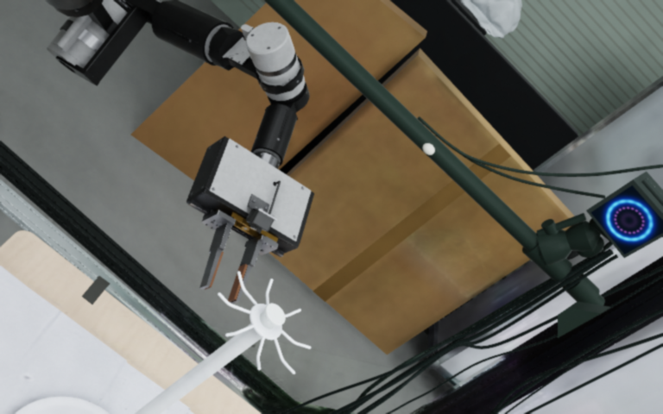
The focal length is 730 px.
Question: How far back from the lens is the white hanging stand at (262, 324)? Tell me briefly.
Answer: 2.3 ft, roughly.

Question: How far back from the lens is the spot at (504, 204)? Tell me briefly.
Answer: 5.0 ft, roughly.

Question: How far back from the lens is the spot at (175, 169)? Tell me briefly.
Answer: 8.1 ft, roughly.

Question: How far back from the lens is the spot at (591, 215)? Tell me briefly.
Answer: 4.8 ft, roughly.

